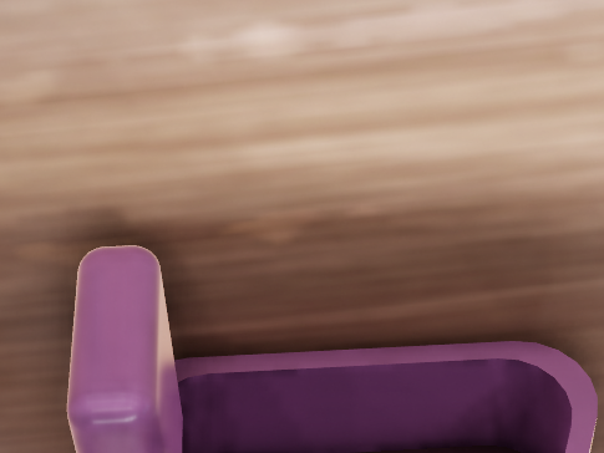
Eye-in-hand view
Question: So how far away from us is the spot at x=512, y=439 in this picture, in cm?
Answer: approximately 13.3cm

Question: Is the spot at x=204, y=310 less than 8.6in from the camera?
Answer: yes

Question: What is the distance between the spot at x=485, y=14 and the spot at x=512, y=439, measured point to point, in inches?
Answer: approximately 1.8in

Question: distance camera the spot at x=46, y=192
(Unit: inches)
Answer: approximately 4.4in

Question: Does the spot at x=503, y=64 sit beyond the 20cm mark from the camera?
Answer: no

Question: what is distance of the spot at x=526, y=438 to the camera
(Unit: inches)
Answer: approximately 5.2in

